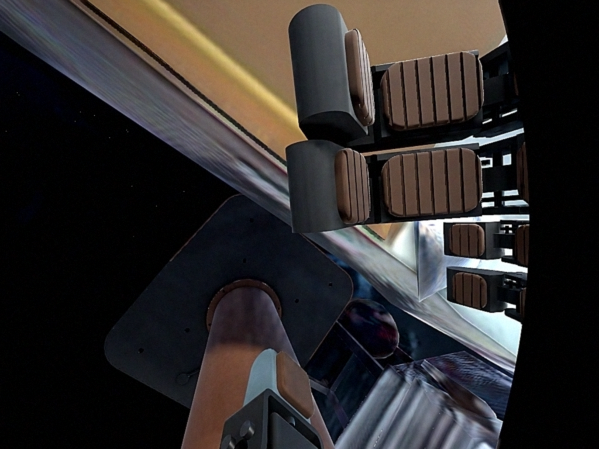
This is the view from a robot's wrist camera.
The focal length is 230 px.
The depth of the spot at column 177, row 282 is 0.564 m.
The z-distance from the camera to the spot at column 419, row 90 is 0.061 m.
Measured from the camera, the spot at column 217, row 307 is 0.543 m away.
